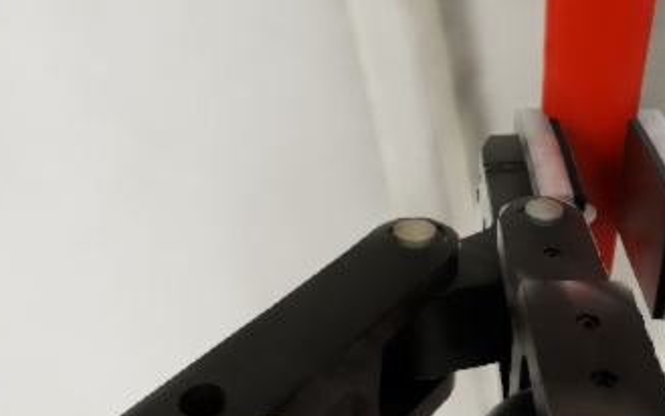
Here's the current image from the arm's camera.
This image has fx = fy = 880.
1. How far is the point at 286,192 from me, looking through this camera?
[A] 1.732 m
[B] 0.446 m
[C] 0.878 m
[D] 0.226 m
D
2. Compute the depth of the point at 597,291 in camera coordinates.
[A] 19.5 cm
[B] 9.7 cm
B
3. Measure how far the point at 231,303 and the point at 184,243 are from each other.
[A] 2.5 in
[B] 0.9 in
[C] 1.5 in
B
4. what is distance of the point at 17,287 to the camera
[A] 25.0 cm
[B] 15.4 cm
A
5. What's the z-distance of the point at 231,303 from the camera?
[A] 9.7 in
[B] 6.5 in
A
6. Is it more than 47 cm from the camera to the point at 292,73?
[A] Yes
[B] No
B
